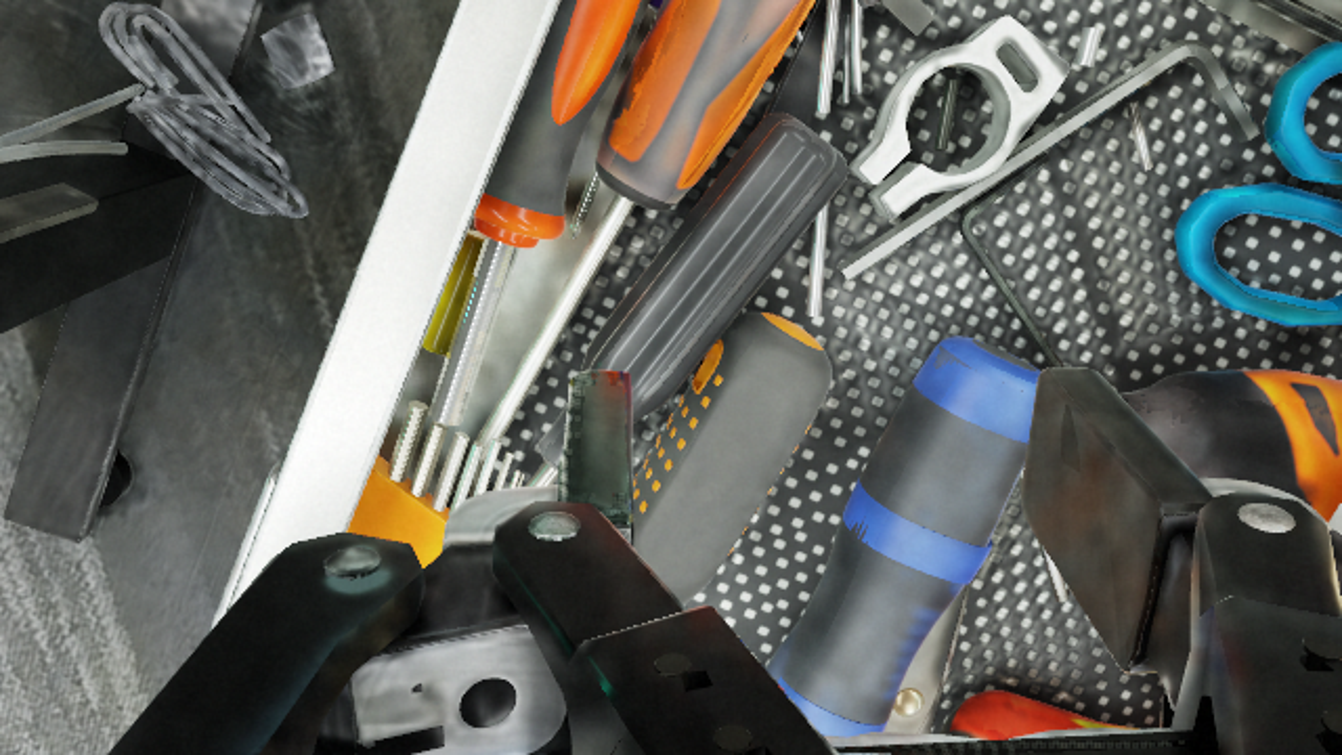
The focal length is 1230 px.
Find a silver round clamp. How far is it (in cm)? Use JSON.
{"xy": [1032, 89], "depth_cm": 29.2}
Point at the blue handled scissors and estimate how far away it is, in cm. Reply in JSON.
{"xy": [1257, 300], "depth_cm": 31.6}
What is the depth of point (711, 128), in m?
0.28
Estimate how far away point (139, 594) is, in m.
1.14
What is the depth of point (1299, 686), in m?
0.09
